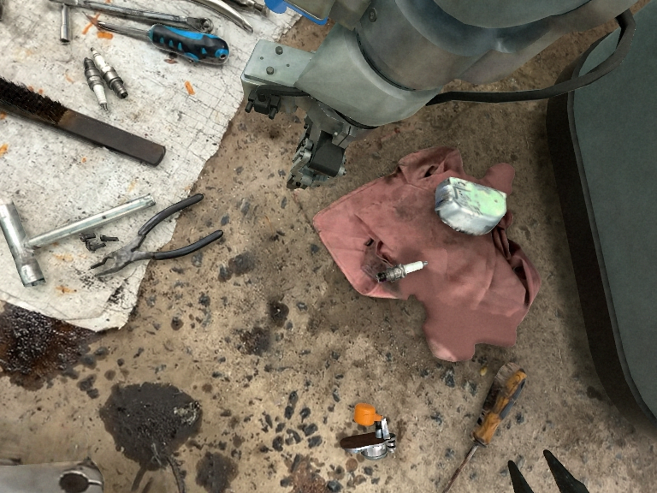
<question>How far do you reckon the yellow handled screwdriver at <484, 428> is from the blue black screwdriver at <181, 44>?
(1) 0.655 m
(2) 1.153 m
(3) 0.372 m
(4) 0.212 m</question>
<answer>1</answer>
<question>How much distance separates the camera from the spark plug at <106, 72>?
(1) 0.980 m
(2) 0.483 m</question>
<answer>2</answer>
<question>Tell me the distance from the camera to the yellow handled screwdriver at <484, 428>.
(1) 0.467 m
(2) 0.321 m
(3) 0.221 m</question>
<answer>1</answer>
